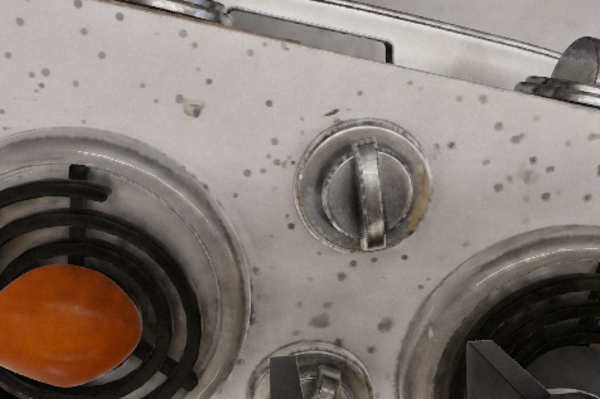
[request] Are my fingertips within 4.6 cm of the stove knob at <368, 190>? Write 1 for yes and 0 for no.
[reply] 0
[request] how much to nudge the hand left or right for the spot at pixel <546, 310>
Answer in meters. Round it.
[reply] Right by 0.08 m
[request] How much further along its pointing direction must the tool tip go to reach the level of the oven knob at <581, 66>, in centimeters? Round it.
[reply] 12 cm
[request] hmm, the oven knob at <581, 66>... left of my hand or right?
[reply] Right
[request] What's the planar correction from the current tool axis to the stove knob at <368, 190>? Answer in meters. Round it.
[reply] Right by 0.01 m, then up by 0.04 m
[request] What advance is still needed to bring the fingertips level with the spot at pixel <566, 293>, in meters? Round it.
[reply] 0.07 m
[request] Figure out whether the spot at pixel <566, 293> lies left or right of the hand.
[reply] Right
